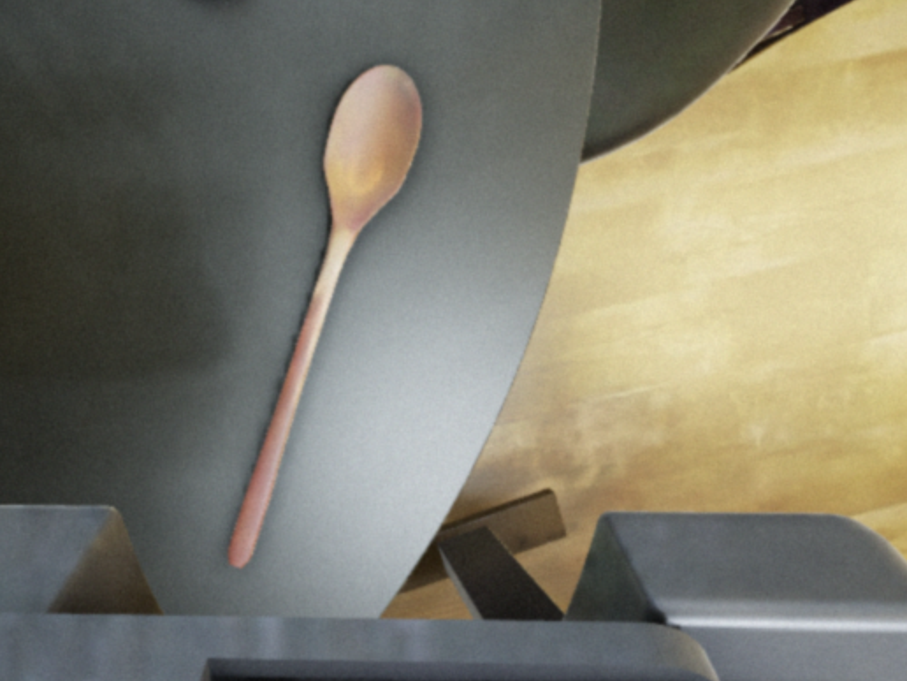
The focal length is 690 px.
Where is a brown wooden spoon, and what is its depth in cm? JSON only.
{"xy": [359, 171], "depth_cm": 31.4}
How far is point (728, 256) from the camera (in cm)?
113.4
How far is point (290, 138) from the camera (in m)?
0.313
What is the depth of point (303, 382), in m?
0.319
